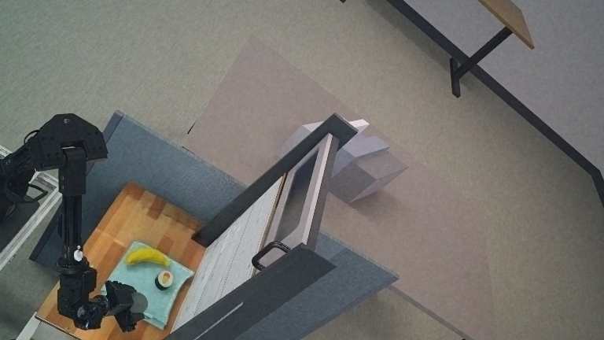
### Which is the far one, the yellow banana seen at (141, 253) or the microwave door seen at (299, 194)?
the yellow banana

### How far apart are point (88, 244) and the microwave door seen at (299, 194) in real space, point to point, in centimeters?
49.2 cm

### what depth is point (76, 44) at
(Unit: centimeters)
Somewhere near 212.5 cm.

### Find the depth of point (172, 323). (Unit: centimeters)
109.6 cm.

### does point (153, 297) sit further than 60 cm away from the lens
Yes.

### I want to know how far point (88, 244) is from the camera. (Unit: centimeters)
Somewhere near 108.3 cm.

